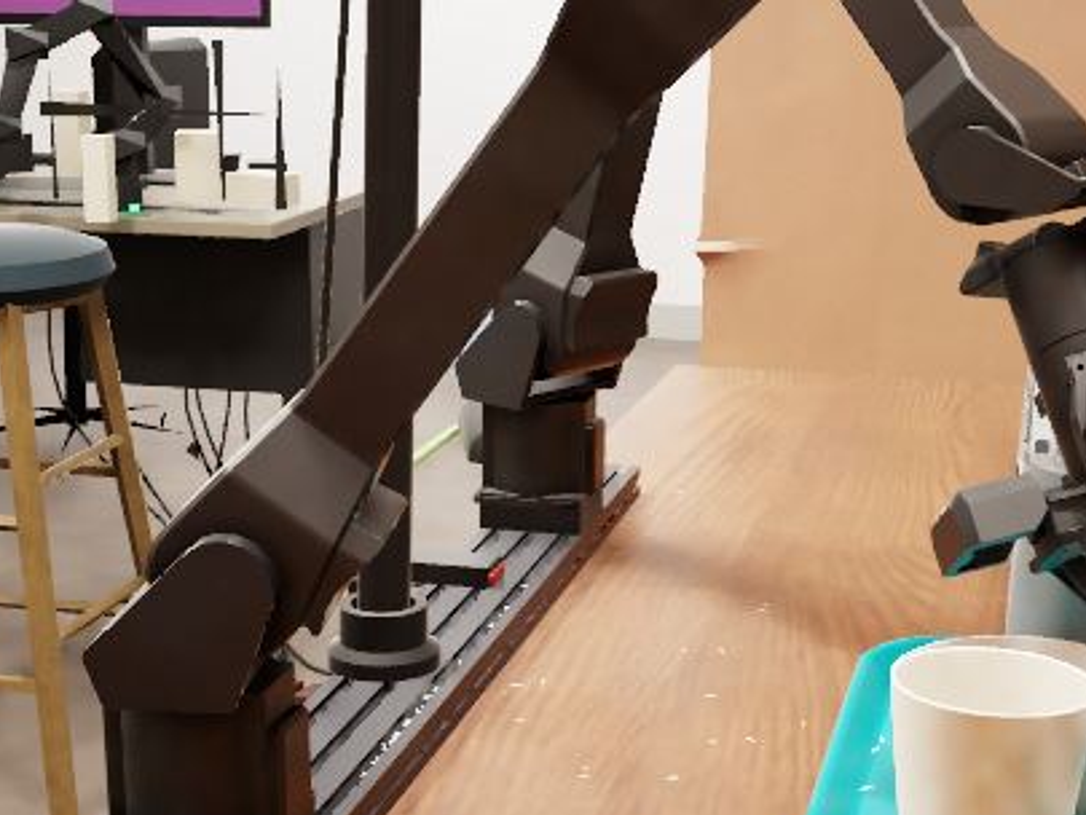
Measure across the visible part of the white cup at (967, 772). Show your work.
Physical size ~ 6.7 cm
Opposite edges: (896, 764), (1080, 787)
Size in the image = sqrt((1080 - 896)**2 + (787 - 764)**2) = 185 px
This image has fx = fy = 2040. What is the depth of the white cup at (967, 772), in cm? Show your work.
Depth = focal length * physical size / size in the image = 2040 * 6.7 / 185 = 73.9 cm
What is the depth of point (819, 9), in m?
1.657
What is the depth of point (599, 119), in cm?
65.1
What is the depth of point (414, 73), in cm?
89.8
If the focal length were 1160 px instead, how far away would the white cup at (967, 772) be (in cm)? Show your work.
Depth = focal length * physical size / size in the image = 1160 * 6.7 / 185 = 42.0 cm
